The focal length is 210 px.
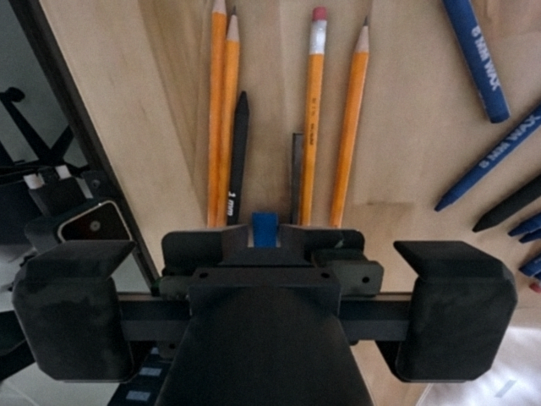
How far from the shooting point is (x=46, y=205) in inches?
5.10

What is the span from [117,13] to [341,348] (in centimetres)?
19.0

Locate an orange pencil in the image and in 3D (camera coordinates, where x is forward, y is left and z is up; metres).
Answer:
(357, 66), at (0.115, -0.046, 0.073)

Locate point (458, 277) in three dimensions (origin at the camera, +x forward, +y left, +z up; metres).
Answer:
(0.075, -0.065, -0.026)

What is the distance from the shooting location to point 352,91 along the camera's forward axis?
0.396 ft

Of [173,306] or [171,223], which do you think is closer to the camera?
[173,306]

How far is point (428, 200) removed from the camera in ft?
0.503

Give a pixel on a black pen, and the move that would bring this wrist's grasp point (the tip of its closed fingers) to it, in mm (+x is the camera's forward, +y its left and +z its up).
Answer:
[232, 217], offset (-11, 24, 10)

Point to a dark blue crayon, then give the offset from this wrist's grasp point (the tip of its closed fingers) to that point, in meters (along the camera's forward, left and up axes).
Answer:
(498, 155), offset (-0.044, -0.140, 0.049)

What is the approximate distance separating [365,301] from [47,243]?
0.185 metres

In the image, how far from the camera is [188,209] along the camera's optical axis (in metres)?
0.173

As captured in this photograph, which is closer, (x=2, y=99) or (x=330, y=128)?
(x=330, y=128)

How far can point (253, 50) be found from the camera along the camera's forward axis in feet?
0.397

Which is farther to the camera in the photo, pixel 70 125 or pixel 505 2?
pixel 70 125

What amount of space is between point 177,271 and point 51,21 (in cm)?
16.6

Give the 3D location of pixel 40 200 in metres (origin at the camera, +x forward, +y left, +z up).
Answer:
(0.128, 0.145, 0.002)

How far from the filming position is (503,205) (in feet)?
0.473

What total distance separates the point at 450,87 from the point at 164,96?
0.172m

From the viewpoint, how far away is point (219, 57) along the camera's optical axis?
117 mm

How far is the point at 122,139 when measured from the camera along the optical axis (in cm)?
15.1
